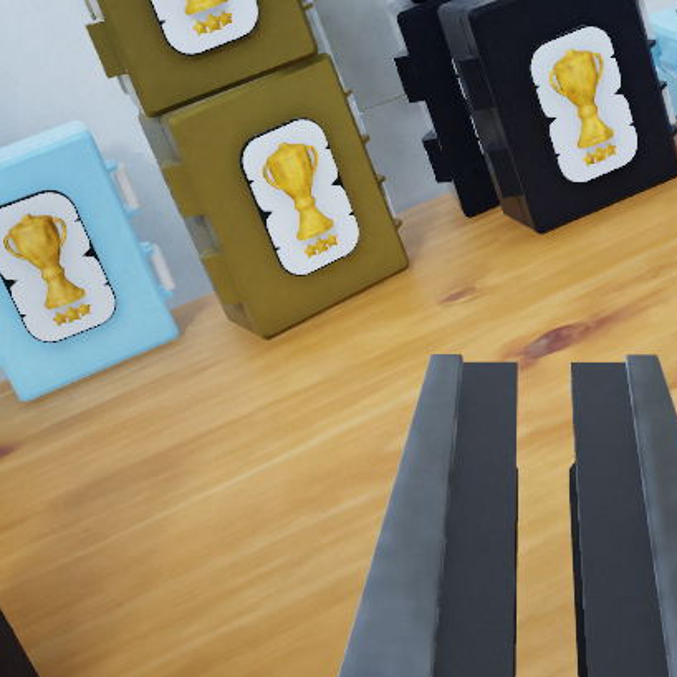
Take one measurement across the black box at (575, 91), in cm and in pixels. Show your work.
Real size ≈ 10.0 cm
Opposite edges: (473, 125), (655, 65)
Size in pixels = sqrt((655 - 473)^2 + (125 - 65)^2) = 192 px
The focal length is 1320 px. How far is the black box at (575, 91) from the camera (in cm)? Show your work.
Depth = focal length * real size / size in pixels = 1320 * 10.0 / 192 = 68.8 cm
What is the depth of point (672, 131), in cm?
69.6
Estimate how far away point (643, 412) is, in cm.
16.6
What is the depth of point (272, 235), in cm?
65.4
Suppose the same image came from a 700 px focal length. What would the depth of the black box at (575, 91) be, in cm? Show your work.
Depth = focal length * real size / size in pixels = 700 * 10.0 / 192 = 36.5 cm
